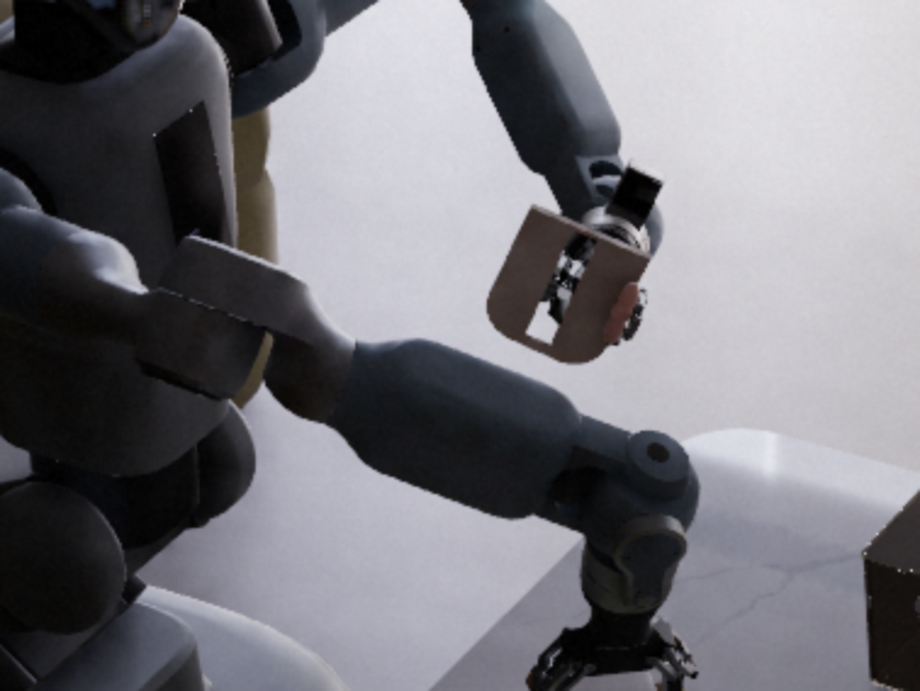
the slotted plate breadth	0.12 m
the slotted plate range from camera	3.53 m
